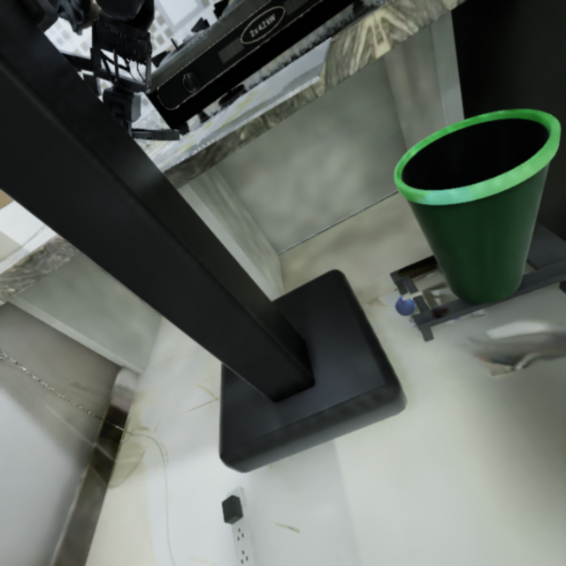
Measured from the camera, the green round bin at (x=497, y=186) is 21.7in away.
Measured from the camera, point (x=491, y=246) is 26.8in away.
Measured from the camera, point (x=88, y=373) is 57.9in away.
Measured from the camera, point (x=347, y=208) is 66.1in away.
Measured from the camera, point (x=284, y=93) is 19.7in away.
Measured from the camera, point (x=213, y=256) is 24.3in away.
